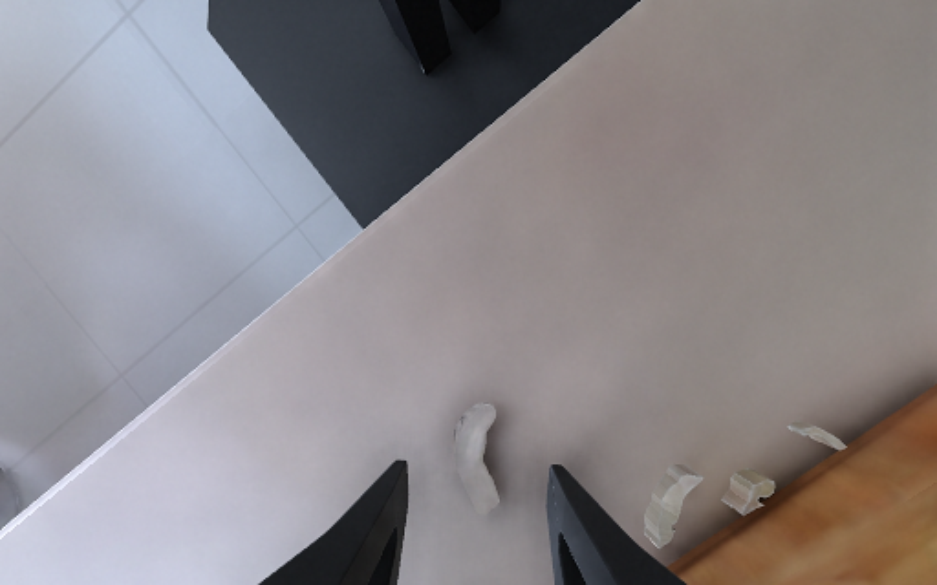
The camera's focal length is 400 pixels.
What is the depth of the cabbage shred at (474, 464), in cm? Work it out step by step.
Real size ≈ 2.9 cm
Edge pixels: (472, 406), (477, 511)
Size in the image = √((477 - 472)² + (511 - 406)²) = 105 px
Depth = focal length · real size / size in the image = 400 · 2.9 / 105 = 11.0 cm
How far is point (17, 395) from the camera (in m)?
1.019
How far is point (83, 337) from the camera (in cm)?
98.7
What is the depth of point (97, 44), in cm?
90.2
